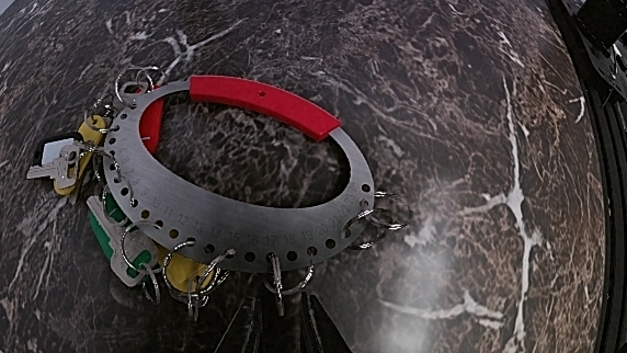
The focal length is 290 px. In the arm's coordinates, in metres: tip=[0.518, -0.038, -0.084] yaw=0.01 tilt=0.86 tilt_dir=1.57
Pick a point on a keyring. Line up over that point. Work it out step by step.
Keyring: at (207, 217)
Going straight down, the gripper lands at: (280, 306)
Offset right in the image ≈ -0.028 m
Offset up in the image ≈ 0.035 m
Image right, in the arm's axes = (cos(yaw), sin(yaw)) = (cos(0.01), sin(0.01)) = (1.000, 0.010)
Image up, in the arm's axes = (-sin(yaw), cos(yaw)) = (-0.010, 1.000)
Move = offset right × image right + offset up × image up = -0.028 × (1.000, 0.010) + 0.035 × (-0.010, 1.000) = (-0.028, 0.035) m
Goal = tip + move = (0.518, -0.038) + (-0.028, 0.035) = (0.490, -0.003) m
Distance to move = √((-0.028)² + 0.035²) = 0.045 m
Lined up before the move (within 0.02 m)? 0.045 ≥ 0.02, so no
